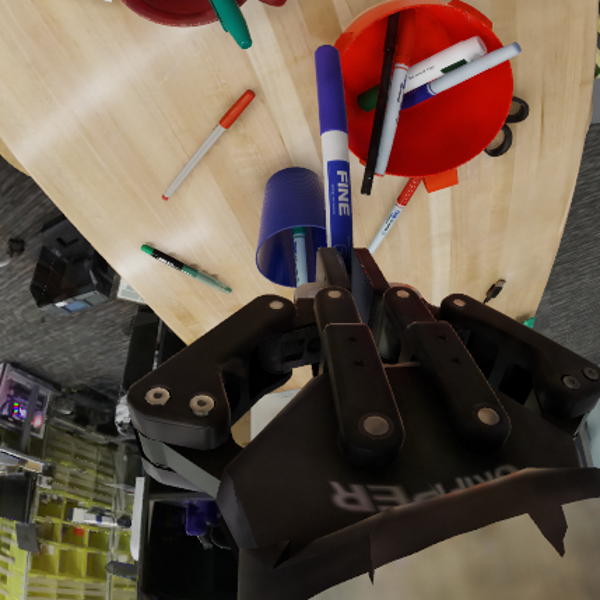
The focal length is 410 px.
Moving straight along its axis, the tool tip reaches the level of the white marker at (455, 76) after 134 mm.
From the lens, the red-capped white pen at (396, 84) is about 256 mm away.
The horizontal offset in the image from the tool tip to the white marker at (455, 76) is 106 mm to the right.
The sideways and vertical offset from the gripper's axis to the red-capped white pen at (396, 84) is 66 mm to the right and 79 mm up.
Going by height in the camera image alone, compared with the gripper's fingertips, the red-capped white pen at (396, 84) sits higher.
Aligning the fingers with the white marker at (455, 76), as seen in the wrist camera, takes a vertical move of 91 mm up.
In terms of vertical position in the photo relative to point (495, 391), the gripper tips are further up.
